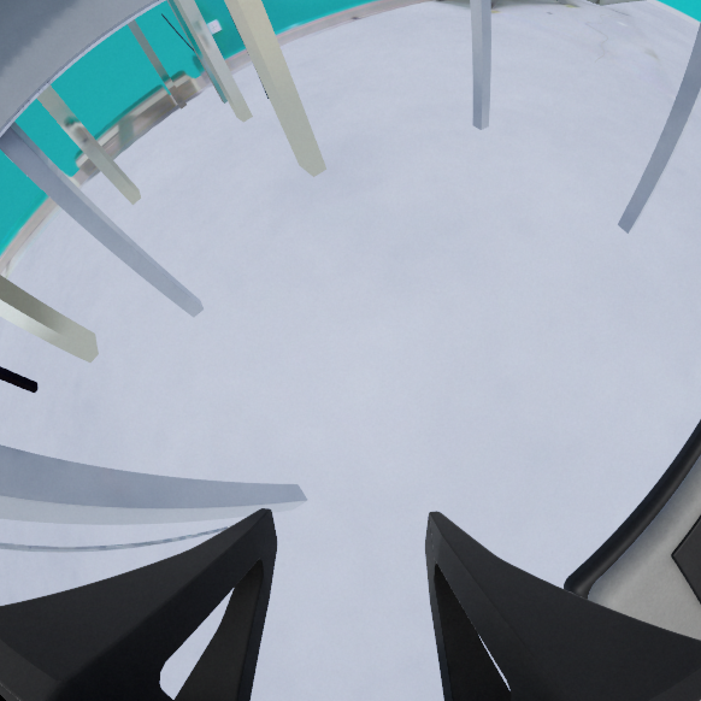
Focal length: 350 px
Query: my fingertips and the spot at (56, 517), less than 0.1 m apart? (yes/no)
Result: No
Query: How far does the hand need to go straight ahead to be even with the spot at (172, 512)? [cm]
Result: Roughly 17.0 cm.
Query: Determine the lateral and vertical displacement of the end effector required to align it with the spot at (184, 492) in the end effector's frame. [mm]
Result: It's 193 mm left and 154 mm down.
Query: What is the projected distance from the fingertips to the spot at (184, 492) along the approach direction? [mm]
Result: Still 202 mm.
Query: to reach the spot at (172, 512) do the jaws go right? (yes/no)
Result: No
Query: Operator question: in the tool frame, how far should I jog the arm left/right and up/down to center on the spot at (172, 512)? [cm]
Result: Move 19.3 cm left and 15.8 cm down.
